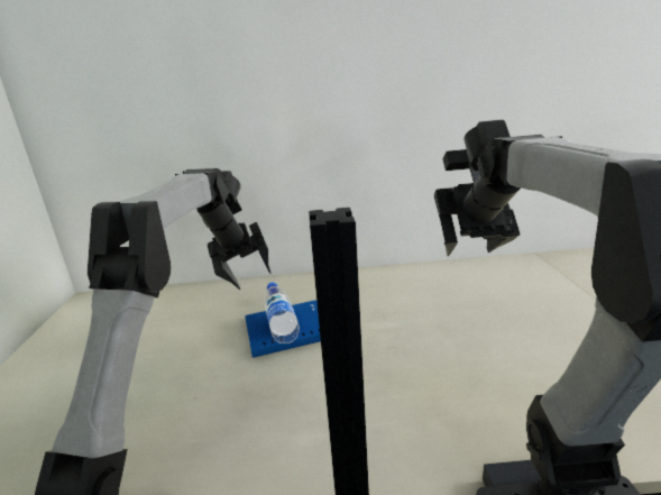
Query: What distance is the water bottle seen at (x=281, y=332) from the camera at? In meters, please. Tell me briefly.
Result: Approximately 0.853m.
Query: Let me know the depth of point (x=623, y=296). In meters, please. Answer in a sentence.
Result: I'd say 0.323m.
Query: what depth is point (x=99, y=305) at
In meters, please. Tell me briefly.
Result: Maybe 0.510m.
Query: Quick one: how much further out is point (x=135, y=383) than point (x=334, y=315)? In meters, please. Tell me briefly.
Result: Around 0.525m, I think.
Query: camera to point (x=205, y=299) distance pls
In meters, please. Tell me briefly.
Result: Roughly 1.099m.
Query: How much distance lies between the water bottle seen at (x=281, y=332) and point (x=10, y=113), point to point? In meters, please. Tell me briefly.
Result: Somewhere around 0.889m.
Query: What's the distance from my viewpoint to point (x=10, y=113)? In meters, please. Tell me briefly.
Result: Close to 0.947m.
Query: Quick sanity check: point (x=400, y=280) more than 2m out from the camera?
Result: no
